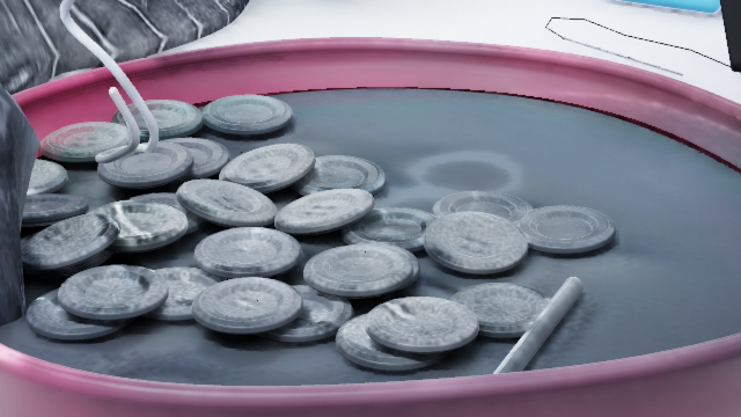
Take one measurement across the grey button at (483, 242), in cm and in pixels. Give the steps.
Actual span ≈ 2.5 cm
Endpoints: (423, 242), (527, 242)
Span in pixels = 527 - 423 = 104 px
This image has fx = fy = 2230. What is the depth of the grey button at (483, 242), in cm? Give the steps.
Distance = focal length · actual span / span in pixels = 2230 · 2.5 / 104 = 53.6 cm
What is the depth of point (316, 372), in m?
0.48
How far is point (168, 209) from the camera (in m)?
0.54
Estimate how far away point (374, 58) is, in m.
0.63
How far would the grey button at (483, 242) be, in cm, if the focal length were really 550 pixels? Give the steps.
Distance = focal length · actual span / span in pixels = 550 · 2.5 / 104 = 13.2 cm
